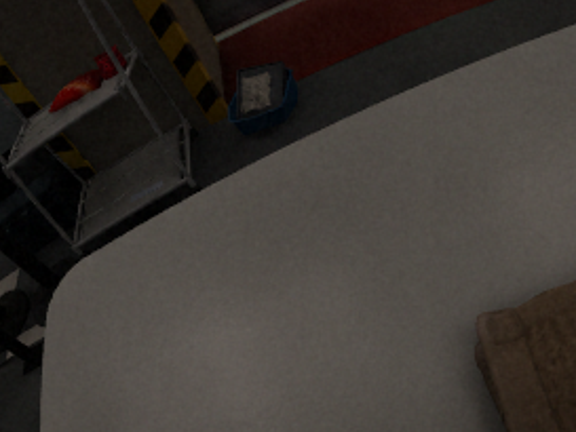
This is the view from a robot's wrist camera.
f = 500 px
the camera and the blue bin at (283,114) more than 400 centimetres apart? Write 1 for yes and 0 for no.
0
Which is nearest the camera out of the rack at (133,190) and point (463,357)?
point (463,357)
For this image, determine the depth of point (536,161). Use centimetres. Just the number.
23.9
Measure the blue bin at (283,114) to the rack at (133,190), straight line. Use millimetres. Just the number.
619
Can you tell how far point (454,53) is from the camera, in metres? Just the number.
1.692
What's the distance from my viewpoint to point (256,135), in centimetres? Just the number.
184.6
